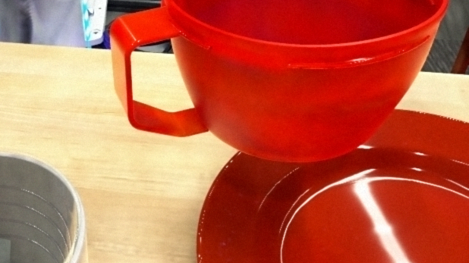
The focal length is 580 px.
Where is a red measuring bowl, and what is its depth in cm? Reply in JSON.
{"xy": [272, 52], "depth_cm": 24.0}
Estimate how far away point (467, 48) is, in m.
1.557
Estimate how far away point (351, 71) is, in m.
0.244
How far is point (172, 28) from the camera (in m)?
0.270
